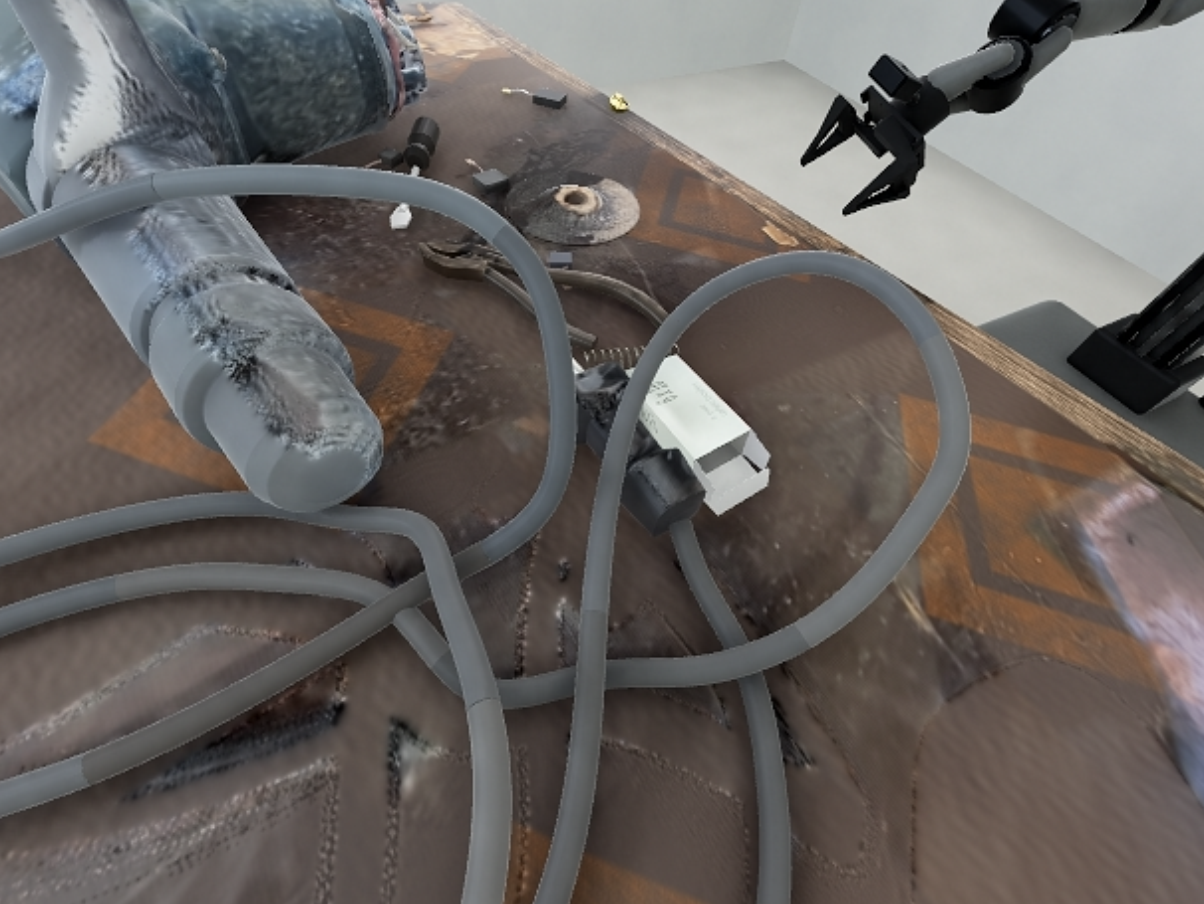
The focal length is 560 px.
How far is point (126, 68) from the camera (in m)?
0.21
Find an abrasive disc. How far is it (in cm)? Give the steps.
Position in the image: (543, 213)
Endpoints: (506, 208), (639, 208)
Apparent size = 639 - 506 = 133 px
Physical size ≈ 8.2 cm
Distance from the camera = focal length * physical size / apparent size = 560 * 8.2 / 133 = 34.5 cm
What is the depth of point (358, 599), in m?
0.18
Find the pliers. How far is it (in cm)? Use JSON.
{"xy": [469, 265], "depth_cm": 29.1}
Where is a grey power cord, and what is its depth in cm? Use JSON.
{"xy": [589, 410], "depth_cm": 21.6}
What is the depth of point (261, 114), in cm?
30.1
